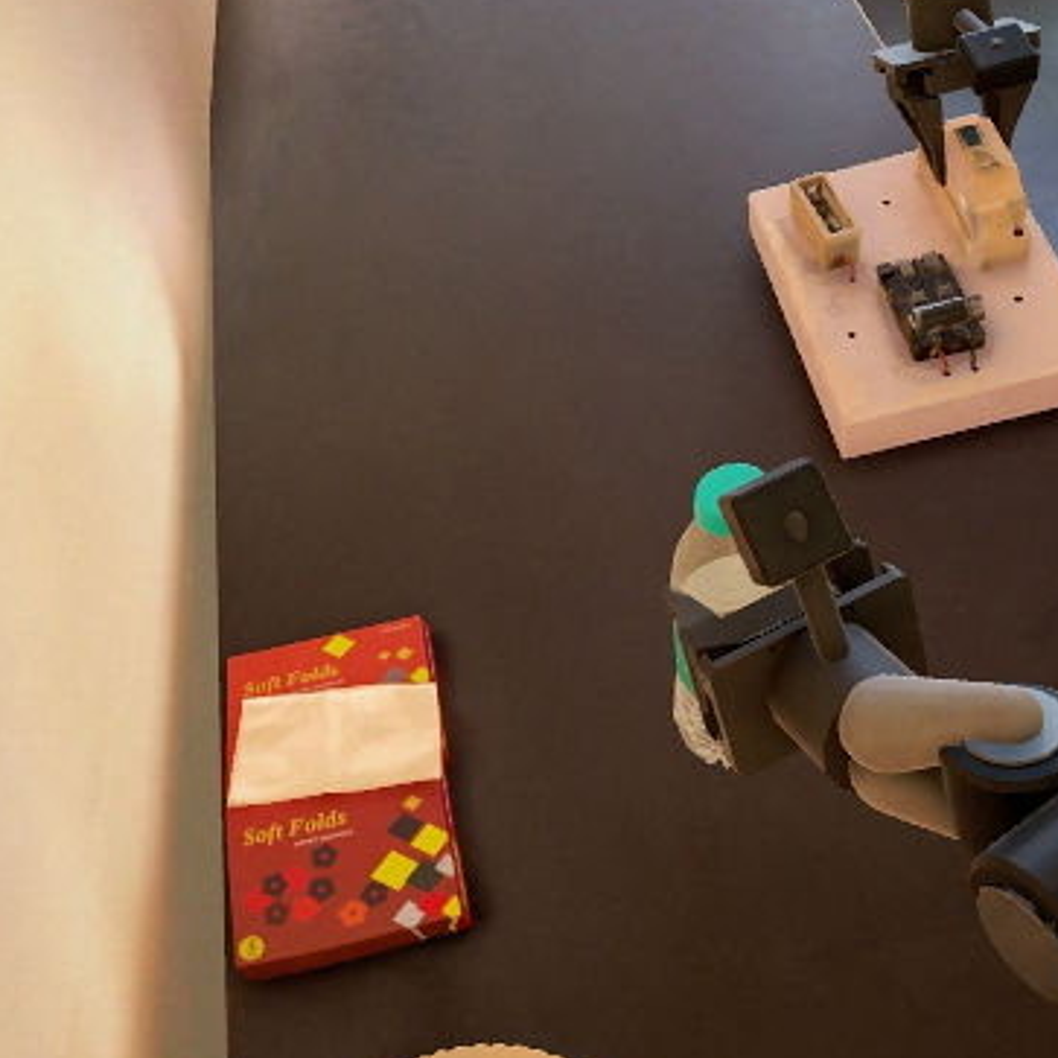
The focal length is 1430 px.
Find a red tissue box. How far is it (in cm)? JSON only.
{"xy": [327, 910], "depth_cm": 83.1}
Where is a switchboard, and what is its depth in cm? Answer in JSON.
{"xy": [945, 351], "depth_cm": 99.2}
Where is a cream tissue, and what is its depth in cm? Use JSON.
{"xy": [281, 770], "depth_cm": 89.1}
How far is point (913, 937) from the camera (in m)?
0.784
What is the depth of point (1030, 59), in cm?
91.8
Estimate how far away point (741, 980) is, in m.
0.785
